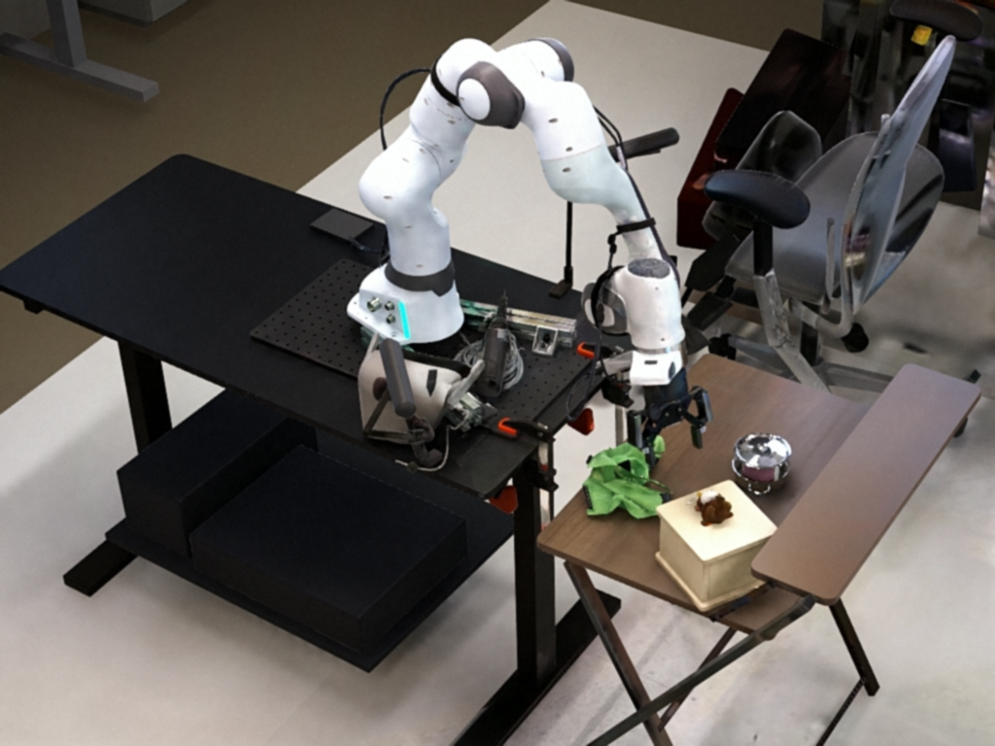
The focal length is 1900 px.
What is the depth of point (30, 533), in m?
4.383
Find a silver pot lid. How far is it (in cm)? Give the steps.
Pixel: (760, 449)
Edges: (733, 451), (790, 451)
Apparent size = 790 − 733 = 57 px
Physical size ≈ 9.9 cm
Distance = focal length × physical size ÷ apparent size = 1900 × 9.9 ÷ 57 = 330.0 cm
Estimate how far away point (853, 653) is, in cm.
383.2
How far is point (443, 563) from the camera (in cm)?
394.1
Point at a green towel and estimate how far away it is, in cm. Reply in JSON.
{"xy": [600, 496], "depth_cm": 332.1}
